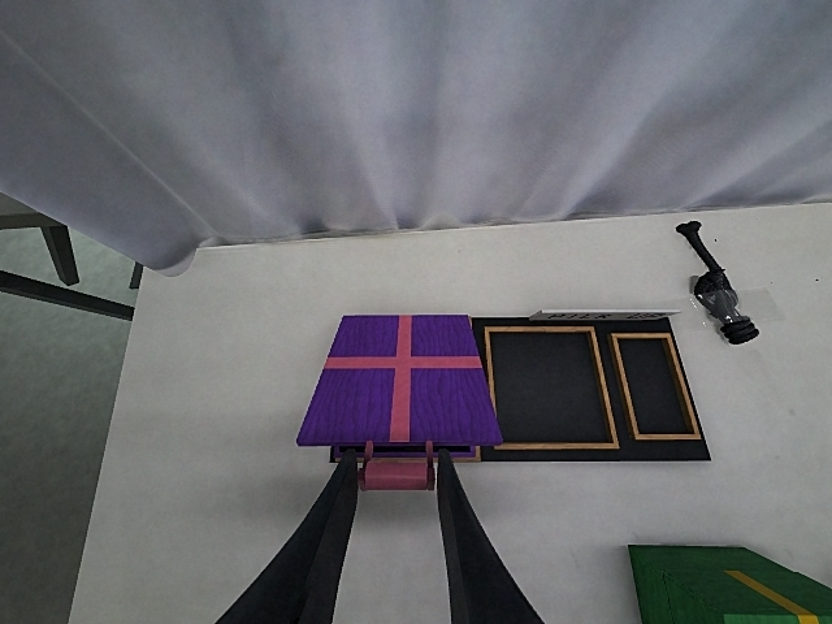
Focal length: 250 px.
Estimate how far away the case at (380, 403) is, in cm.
14.2
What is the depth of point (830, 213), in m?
0.28
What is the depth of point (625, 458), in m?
0.20
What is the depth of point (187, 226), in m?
0.25
